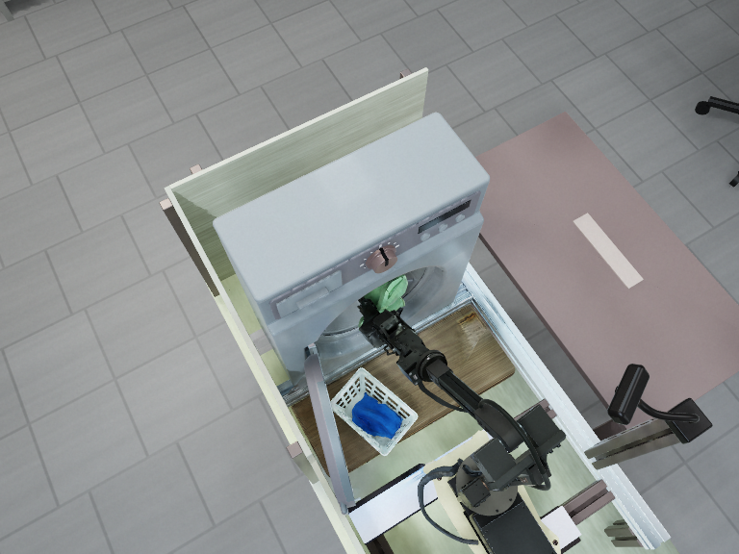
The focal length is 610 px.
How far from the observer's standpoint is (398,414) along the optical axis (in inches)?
46.82

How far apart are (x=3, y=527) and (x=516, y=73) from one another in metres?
2.591

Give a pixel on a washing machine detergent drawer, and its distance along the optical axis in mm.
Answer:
[320,290], 852 mm

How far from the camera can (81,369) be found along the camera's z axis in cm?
212.5

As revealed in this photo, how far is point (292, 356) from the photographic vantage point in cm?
99.4

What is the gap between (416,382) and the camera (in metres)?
0.871

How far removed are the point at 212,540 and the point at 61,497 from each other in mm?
514

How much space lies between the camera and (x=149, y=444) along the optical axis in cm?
202.3

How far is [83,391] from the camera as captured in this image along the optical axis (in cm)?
209.4

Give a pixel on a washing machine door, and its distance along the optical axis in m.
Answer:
(329,440), 0.863 m

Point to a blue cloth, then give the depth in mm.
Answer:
(387, 426), 1167 mm

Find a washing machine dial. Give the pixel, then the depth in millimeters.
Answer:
(383, 262), 855 millimeters

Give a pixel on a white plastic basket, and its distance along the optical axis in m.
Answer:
(339, 395), 1.169 m

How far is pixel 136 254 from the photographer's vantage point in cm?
230.9

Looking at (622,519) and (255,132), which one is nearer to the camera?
(622,519)

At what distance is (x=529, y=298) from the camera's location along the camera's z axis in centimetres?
145.4

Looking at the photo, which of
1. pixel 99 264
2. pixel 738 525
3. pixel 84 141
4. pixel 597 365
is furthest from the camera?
pixel 84 141

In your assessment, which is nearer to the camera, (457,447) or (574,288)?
(457,447)

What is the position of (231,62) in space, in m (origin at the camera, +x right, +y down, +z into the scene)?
(-0.613, -0.951, 2.697)

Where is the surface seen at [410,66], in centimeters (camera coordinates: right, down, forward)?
(18.2, -93.4, 269.8)

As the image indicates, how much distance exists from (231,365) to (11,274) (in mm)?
922

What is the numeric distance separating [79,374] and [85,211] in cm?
66.4
